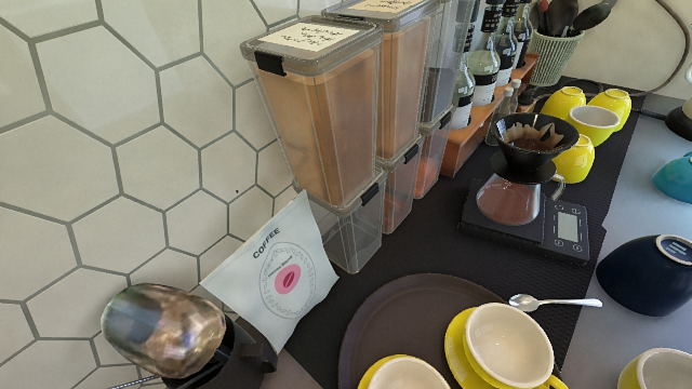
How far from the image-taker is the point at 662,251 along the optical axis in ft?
1.231

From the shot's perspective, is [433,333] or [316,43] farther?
[433,333]

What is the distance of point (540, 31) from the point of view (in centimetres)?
84.1

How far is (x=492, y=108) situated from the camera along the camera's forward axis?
2.198 feet

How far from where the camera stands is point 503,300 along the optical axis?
42.7 centimetres

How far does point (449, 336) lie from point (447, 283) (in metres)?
0.086

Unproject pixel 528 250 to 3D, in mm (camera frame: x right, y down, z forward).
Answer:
(315, 96, 500)

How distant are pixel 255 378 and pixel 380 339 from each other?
0.575 feet

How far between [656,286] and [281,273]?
0.494 metres

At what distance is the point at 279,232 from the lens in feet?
1.183

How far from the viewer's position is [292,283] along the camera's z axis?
399mm

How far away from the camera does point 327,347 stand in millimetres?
425

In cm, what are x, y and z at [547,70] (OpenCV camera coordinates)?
(59.1, -36.3, 84.9)

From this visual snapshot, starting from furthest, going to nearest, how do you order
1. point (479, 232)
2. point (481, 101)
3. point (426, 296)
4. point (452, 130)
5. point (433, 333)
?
point (481, 101) → point (452, 130) → point (479, 232) → point (426, 296) → point (433, 333)

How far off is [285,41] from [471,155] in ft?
1.819

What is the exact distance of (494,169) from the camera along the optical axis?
47.0 centimetres

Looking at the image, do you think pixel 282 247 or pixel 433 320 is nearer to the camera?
pixel 282 247
